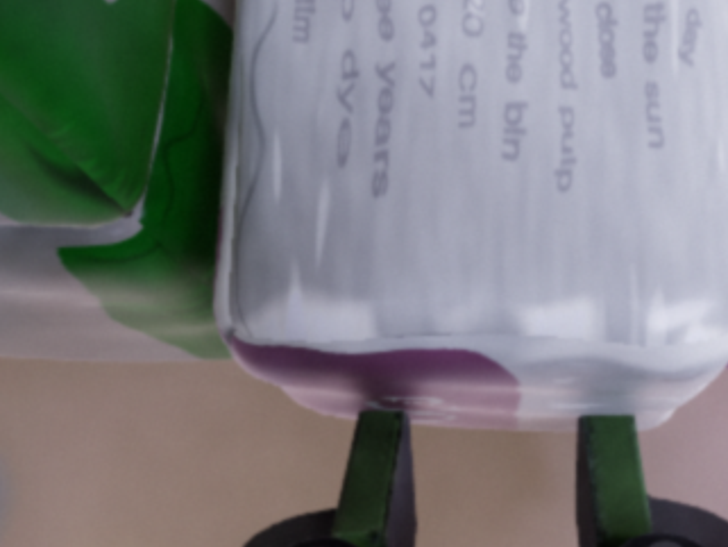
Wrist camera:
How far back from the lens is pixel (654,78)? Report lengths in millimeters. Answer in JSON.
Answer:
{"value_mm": 122}
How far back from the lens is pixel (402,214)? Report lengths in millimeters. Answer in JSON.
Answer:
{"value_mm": 121}
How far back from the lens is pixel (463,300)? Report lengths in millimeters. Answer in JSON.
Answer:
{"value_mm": 119}
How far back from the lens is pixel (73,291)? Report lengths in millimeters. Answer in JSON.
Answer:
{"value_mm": 144}
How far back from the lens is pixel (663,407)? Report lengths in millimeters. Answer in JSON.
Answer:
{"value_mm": 150}
